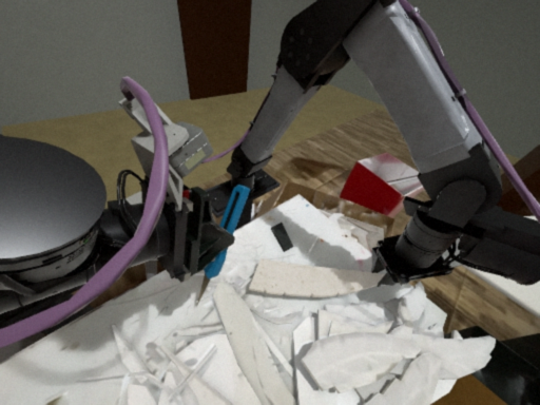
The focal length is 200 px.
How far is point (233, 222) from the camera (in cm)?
28.0
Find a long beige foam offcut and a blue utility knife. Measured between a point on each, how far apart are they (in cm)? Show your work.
Long beige foam offcut: at (294, 276), depth ≈ 38.5 cm
Blue utility knife: at (229, 216), depth ≈ 28.6 cm
Difference across the image ≈ 16.5 cm
Depth difference = 38.5 − 28.6 = 9.9 cm
Distance = √(difference across the image² + depth difference²) = √(16.5² + 9.9²) = 19.2 cm
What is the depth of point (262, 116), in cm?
36.5
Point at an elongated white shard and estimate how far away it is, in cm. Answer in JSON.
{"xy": [339, 370], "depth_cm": 27.8}
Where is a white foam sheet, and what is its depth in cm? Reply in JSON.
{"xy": [223, 355], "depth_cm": 29.5}
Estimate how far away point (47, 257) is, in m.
0.086
